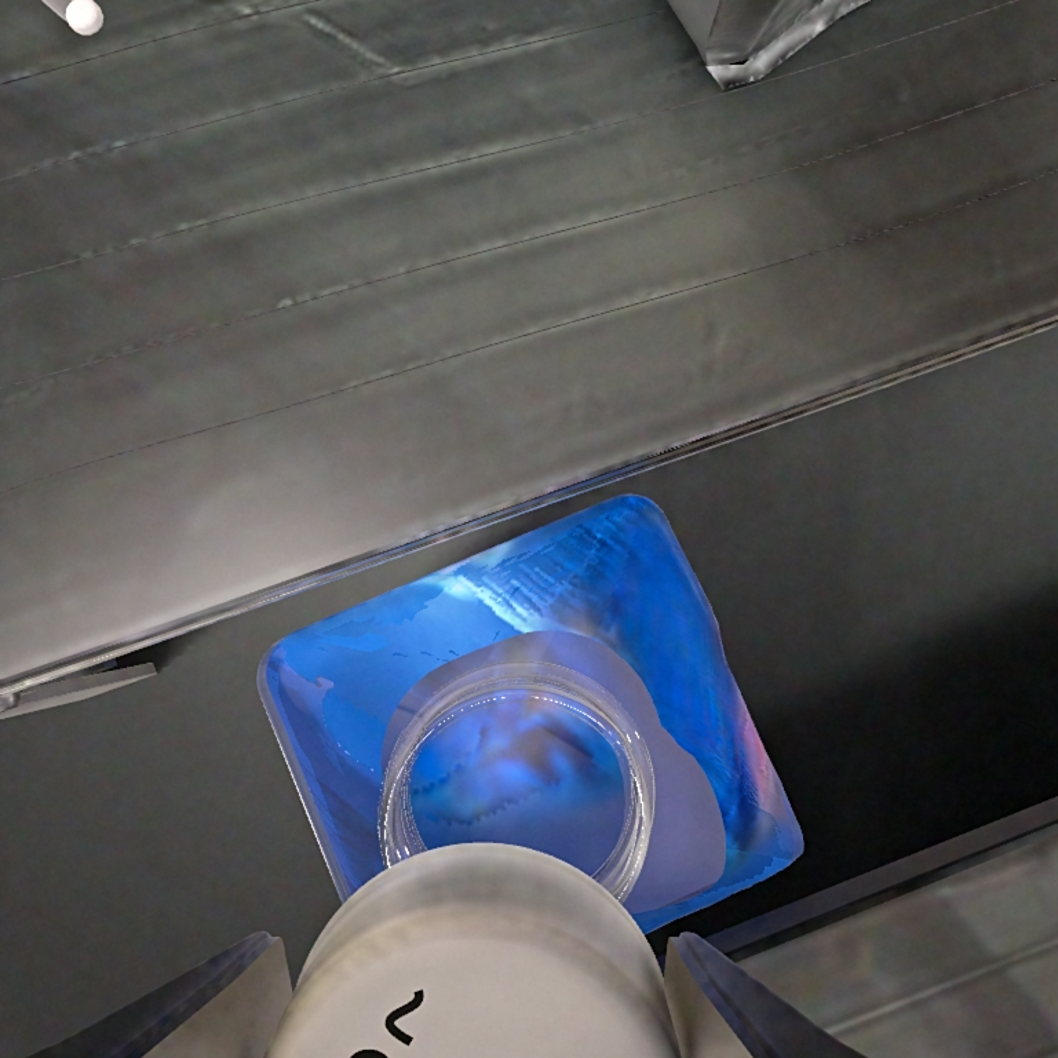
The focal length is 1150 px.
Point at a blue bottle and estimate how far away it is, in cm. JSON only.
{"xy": [537, 700], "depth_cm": 14.2}
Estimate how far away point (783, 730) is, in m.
0.33
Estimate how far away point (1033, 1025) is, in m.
0.17
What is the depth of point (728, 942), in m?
0.17
